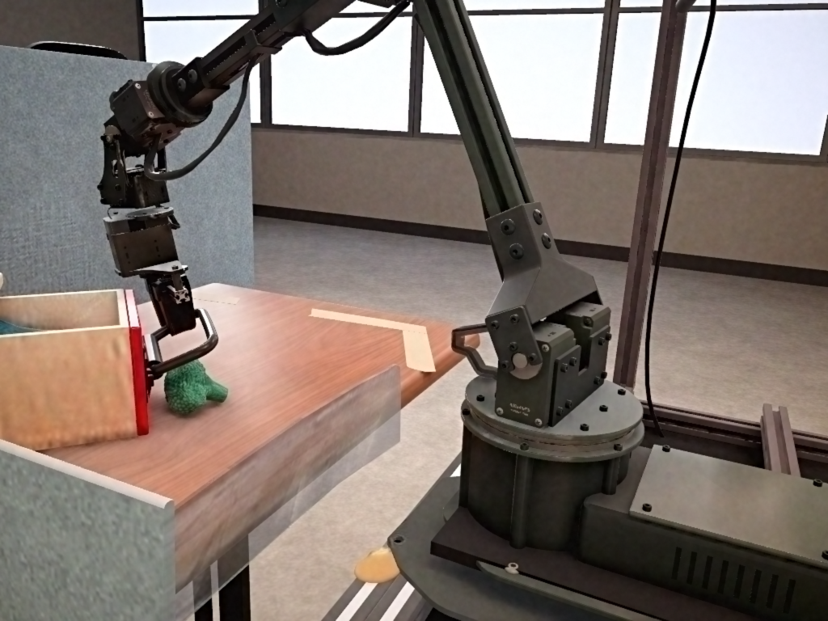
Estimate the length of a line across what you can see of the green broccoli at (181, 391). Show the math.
Real size ≈ 4.0 cm
Endpoints: (165, 399), (212, 379)
Size in pixels = √((212 − 165)² + (399 − 379)²) = 51 px
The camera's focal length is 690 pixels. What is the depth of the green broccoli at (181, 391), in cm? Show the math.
Distance = focal length × real size ÷ size in pixels = 690 × 4.0 ÷ 51 = 54.1 cm
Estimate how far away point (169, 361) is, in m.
0.53
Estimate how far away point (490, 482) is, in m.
0.38
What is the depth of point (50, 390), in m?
0.49
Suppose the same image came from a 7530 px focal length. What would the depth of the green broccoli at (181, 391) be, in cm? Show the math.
Distance = focal length × real size ÷ size in pixels = 7530 × 4.0 ÷ 51 = 590.6 cm
